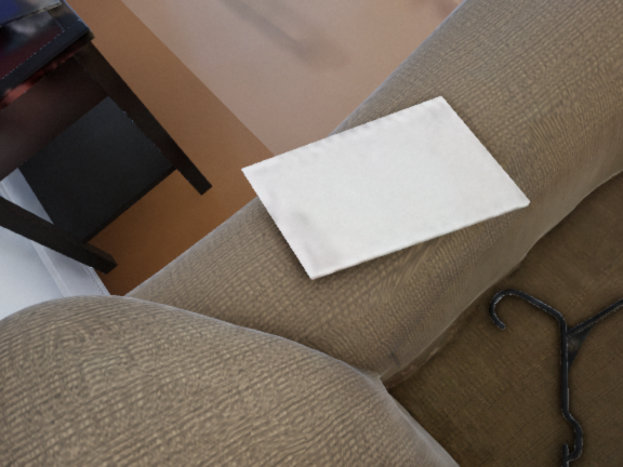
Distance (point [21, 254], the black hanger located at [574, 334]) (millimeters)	1114
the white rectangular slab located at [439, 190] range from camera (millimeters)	415
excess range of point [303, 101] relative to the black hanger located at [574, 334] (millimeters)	789
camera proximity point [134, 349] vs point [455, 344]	point [134, 349]
